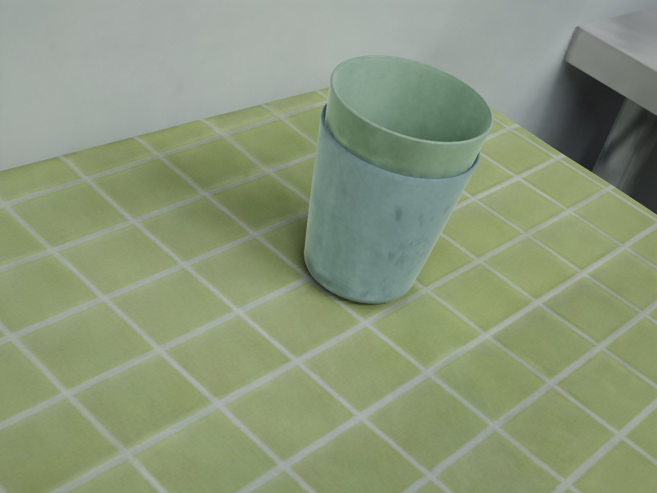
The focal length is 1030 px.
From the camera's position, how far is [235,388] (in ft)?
1.438

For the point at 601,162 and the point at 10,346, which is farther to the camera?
the point at 601,162

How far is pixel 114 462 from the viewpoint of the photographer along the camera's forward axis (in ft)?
1.286

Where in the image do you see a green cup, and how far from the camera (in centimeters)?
(451, 126), 49.7 centimeters

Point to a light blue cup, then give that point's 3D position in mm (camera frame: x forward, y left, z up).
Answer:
(378, 230), at (466, -22, 7)

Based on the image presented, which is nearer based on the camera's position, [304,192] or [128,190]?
[128,190]

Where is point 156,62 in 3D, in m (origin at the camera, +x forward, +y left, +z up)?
(0.552, 0.092, 0.098)

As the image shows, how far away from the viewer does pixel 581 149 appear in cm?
103.1

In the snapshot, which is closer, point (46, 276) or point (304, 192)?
point (46, 276)

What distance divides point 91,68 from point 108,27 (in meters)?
0.022

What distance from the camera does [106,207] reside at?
0.518 m

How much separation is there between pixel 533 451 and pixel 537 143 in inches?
11.15

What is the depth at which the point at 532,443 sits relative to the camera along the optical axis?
0.454 meters

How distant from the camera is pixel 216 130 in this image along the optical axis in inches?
23.54

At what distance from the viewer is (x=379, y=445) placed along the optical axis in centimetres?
43.2

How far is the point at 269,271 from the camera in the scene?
50.7cm

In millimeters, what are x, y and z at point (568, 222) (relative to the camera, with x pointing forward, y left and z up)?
(609, -142, 14)

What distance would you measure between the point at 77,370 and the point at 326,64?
0.303 meters

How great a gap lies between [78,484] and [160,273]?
131mm
